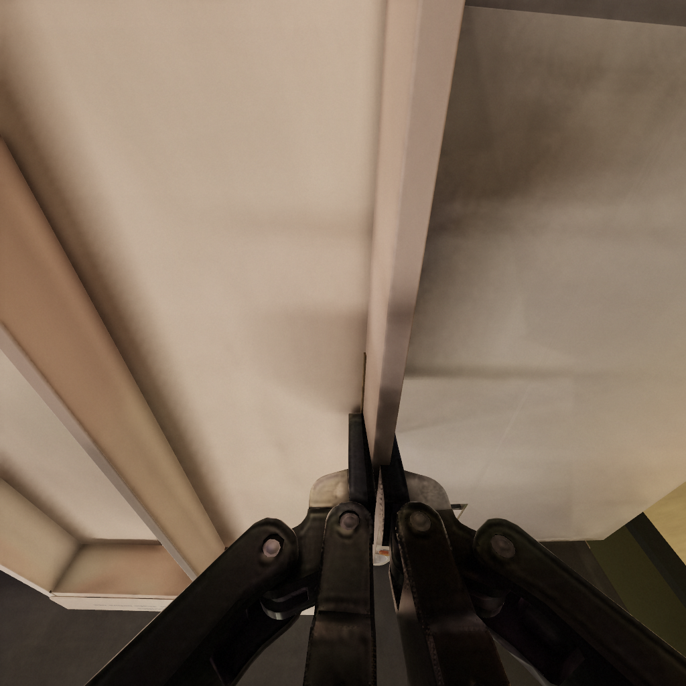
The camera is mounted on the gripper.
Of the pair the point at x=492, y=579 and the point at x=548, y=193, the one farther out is the point at x=548, y=193.
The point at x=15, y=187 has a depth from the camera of 6.9 cm.
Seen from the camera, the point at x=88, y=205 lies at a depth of 7.5 cm.
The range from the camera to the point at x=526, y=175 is 20.9 cm.
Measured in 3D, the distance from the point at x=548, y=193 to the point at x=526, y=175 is 2.4 cm.
